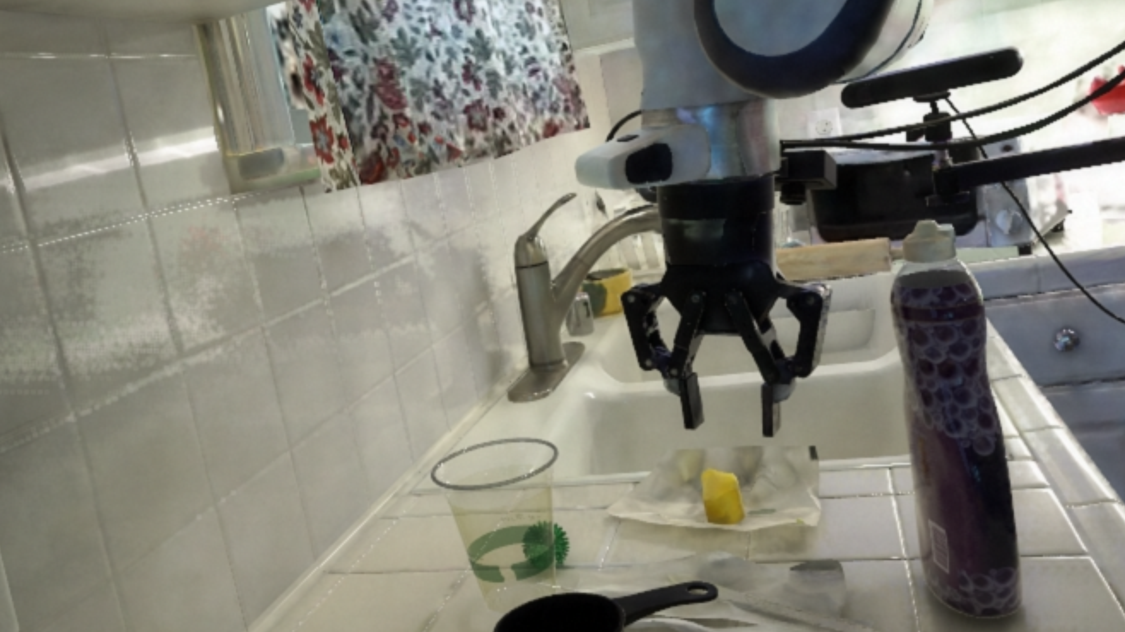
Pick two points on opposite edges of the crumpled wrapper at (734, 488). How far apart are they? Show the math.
True size ≈ 16.0 cm
Opposite edges: (632, 488), (818, 488)
Size in the image = 818 − 632 = 186 px
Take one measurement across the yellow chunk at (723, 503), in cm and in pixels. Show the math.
True size ≈ 4.5 cm
Opposite edges: (717, 471), (727, 524)
Size in the image = √((727 − 717)² + (524 − 471)²) = 54 px
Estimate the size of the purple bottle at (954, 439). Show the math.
True size ≈ 21.7 cm
Opposite edges: (933, 263), (977, 618)
Size in the image = √((977 − 933)² + (618 − 263)²) = 358 px
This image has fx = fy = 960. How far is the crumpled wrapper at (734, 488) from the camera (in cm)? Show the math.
Depth = focal length × true size / size in the image = 960 × 16.0 / 186 = 82.6 cm
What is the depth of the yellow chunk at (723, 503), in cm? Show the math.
Depth = focal length × true size / size in the image = 960 × 4.5 / 54 = 80.0 cm
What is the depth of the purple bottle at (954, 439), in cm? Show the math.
Depth = focal length × true size / size in the image = 960 × 21.7 / 358 = 58.2 cm
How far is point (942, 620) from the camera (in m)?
0.59
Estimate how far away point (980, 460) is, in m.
0.56
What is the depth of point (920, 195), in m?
1.59
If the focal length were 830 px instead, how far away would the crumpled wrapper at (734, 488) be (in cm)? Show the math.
Depth = focal length × true size / size in the image = 830 × 16.0 / 186 = 71.4 cm
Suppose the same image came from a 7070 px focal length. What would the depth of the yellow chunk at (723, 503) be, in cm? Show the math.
Depth = focal length × true size / size in the image = 7070 × 4.5 / 54 = 589.2 cm
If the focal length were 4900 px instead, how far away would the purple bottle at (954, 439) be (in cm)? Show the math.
Depth = focal length × true size / size in the image = 4900 × 21.7 / 358 = 297.0 cm
